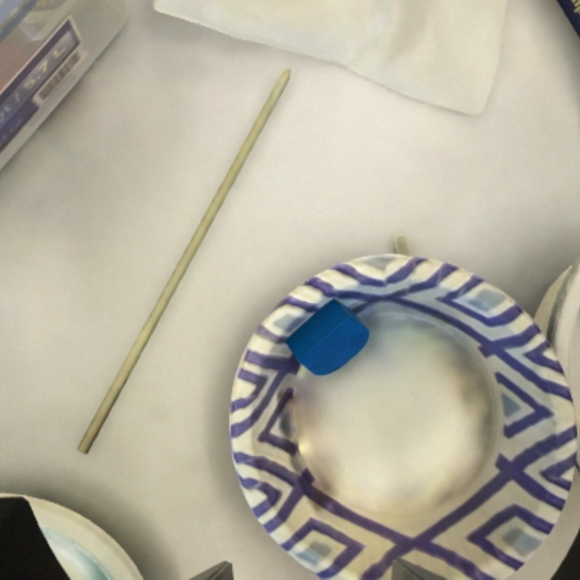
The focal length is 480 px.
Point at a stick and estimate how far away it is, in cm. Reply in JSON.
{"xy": [81, 447], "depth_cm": 23.2}
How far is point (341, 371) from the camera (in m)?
0.248
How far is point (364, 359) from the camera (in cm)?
24.7
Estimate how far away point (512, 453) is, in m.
0.222
